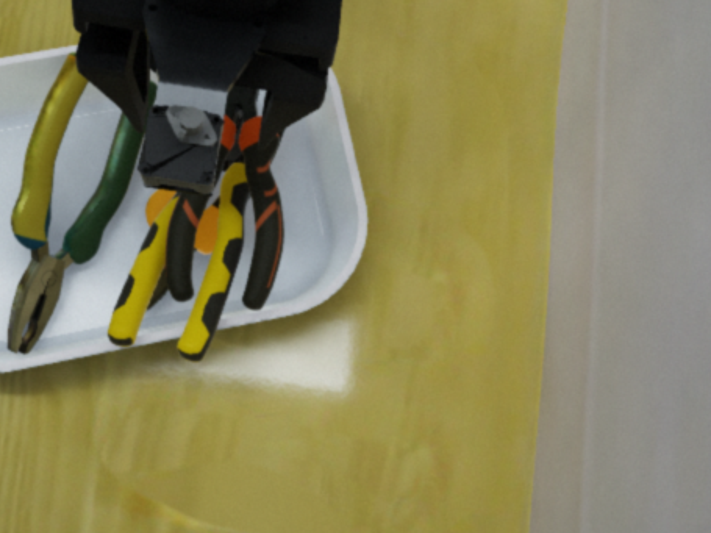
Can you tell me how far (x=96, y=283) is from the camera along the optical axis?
623 millimetres

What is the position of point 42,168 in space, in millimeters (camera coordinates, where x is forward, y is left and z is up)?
(577, 164, 52)

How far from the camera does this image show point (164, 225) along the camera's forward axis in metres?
0.585

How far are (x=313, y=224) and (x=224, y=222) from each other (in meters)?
0.072

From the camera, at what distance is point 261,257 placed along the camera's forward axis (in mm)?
566

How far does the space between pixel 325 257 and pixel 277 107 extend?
0.195 metres

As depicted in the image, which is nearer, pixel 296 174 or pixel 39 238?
pixel 39 238

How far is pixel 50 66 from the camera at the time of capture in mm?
596

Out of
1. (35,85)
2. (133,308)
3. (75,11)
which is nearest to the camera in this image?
(75,11)

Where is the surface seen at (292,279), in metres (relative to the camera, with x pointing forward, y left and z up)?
(0.636, 0.036, -0.007)

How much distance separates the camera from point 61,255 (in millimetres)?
607

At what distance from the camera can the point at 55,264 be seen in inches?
23.68

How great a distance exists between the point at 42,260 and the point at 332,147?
170 mm

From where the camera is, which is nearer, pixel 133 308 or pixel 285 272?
pixel 133 308

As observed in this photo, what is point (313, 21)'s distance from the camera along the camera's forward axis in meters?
0.428

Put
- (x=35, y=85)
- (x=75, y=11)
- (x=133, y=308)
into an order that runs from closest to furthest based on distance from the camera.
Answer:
1. (x=75, y=11)
2. (x=133, y=308)
3. (x=35, y=85)

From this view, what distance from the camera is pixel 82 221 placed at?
0.609 meters

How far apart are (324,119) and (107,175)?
0.126 m

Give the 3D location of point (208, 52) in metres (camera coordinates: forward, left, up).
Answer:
(0.406, 0.054, 0.079)

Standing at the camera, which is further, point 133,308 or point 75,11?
point 133,308

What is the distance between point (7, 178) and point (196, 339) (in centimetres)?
17.0

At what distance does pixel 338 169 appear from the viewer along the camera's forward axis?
61.3 centimetres

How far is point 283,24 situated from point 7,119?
27.1 cm
